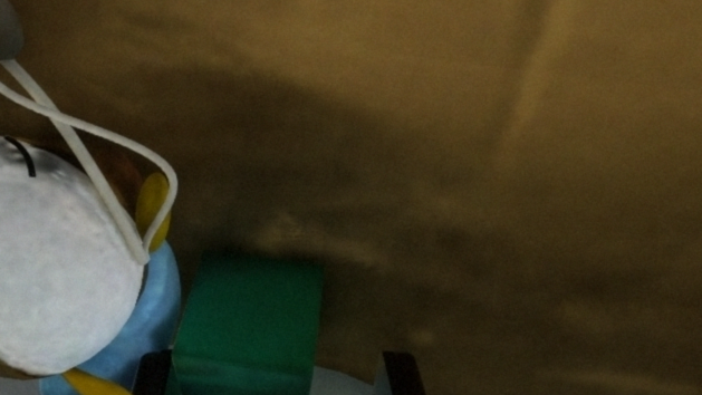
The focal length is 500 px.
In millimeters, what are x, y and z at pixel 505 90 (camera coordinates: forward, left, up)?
(80, -21, 15)

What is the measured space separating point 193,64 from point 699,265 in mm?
94

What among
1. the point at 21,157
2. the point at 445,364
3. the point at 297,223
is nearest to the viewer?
the point at 21,157

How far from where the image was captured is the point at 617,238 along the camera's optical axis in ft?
0.32

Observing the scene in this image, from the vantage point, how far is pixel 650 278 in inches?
4.06

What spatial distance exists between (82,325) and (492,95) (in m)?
0.07

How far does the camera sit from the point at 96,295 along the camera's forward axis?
2.56 inches

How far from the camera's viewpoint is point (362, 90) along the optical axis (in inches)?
3.17

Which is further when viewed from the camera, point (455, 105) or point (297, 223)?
point (297, 223)

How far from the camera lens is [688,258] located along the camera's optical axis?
99 millimetres

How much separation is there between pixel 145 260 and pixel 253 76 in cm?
3.3

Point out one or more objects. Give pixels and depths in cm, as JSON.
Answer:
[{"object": "green block", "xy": [243, 301], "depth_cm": 10.6}]

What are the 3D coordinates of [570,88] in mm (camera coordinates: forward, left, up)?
(79, -29, 14)

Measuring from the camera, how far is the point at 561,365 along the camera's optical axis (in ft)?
0.42

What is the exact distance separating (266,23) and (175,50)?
1.6cm

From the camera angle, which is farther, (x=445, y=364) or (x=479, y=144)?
(x=445, y=364)

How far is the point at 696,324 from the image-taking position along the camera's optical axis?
0.11 metres

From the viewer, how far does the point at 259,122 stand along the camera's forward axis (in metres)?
0.09
